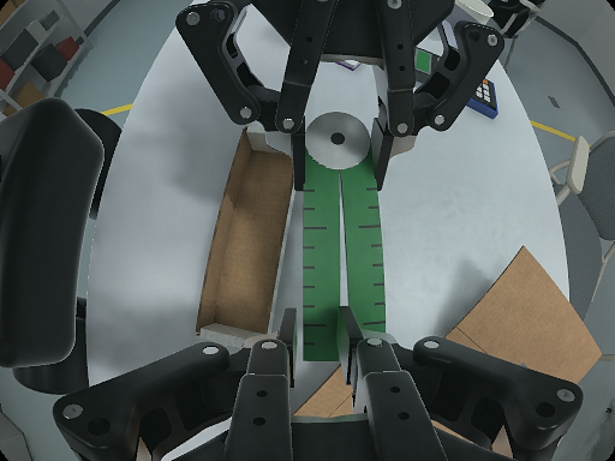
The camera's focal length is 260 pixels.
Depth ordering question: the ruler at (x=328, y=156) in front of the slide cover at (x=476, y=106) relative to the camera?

Yes.

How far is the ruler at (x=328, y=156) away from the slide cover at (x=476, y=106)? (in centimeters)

28.0 centimeters.

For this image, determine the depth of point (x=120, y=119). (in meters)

1.185 meters.

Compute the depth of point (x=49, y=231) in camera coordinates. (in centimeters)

15.4 centimeters.

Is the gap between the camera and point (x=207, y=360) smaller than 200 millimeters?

Yes.

